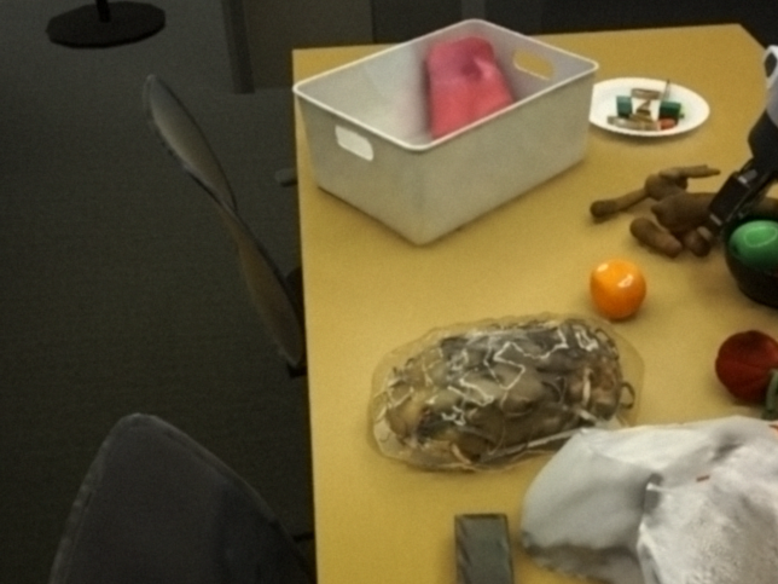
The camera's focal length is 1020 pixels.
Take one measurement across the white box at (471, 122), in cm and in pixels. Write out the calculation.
Physical size ~ 44.8 cm
Opposite edges: (314, 181), (595, 77)
Size in the image = sqrt((595 - 314)**2 + (181 - 77)**2) = 300 px
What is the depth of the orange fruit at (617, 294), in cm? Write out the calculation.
Physical size ~ 7.5 cm
Opposite edges: (617, 259), (617, 317)
Size in the image = 317 - 259 = 58 px
Distance = focal length * physical size / size in the image = 1020 * 7.5 / 58 = 131.9 cm
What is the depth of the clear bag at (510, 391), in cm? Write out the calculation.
Physical size ~ 29.4 cm
Opposite edges: (367, 409), (644, 376)
Size in the image = sqrt((644 - 367)**2 + (409 - 376)**2) = 279 px
Distance = focal length * physical size / size in the image = 1020 * 29.4 / 279 = 107.5 cm
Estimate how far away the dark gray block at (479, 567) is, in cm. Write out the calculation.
Physical size ~ 5.0 cm
Opposite edges: (456, 569), (512, 566)
Size in the image = sqrt((512 - 456)**2 + (569 - 566)**2) = 56 px
Distance = focal length * physical size / size in the image = 1020 * 5.0 / 56 = 91.1 cm
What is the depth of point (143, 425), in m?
0.92
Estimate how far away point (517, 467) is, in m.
1.07
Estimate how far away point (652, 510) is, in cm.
82.9
